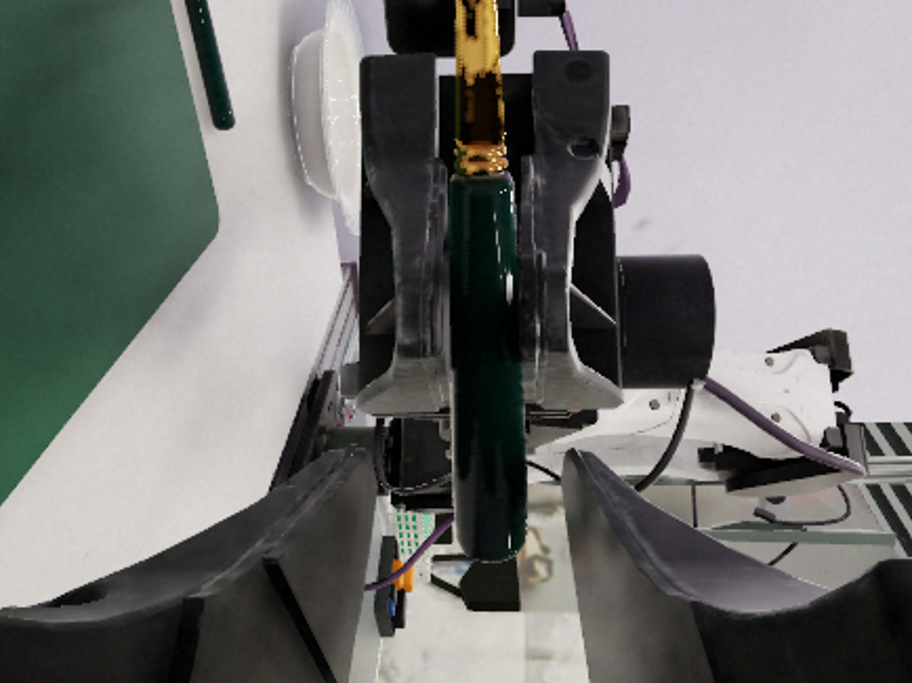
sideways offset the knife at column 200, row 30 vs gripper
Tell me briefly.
6.0 inches to the left, approximately.

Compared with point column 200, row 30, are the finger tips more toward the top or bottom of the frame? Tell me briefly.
The finger tips are closer to the bottom edge than point column 200, row 30.

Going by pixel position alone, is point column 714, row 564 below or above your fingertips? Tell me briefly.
In the picture, point column 714, row 564 is below the fingertips.

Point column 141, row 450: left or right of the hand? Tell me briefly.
Easy: left.

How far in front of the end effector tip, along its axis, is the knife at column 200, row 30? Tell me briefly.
About 12.9 inches, forward only.

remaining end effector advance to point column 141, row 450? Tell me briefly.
Around 4.5 inches to go.

